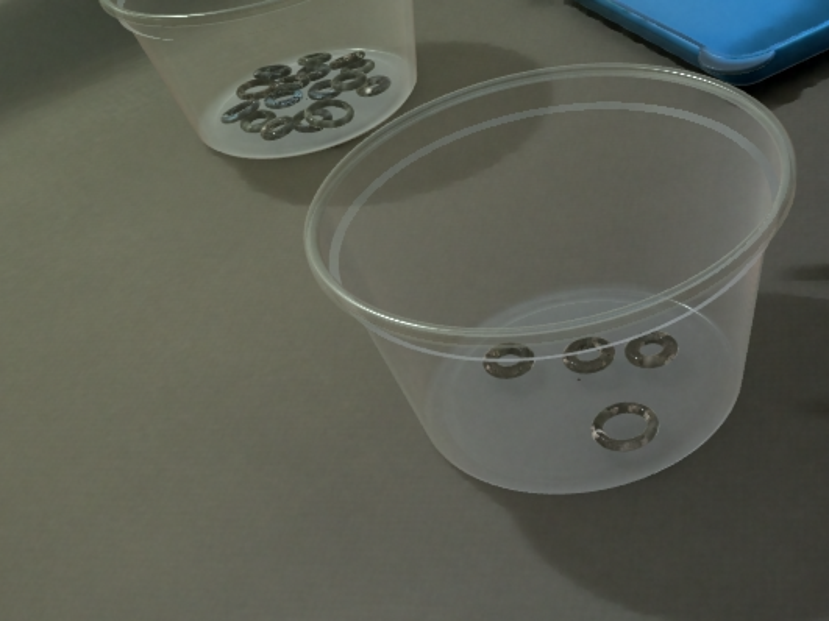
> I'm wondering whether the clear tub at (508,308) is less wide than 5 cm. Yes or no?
no
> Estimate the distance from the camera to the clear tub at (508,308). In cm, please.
35.4 cm
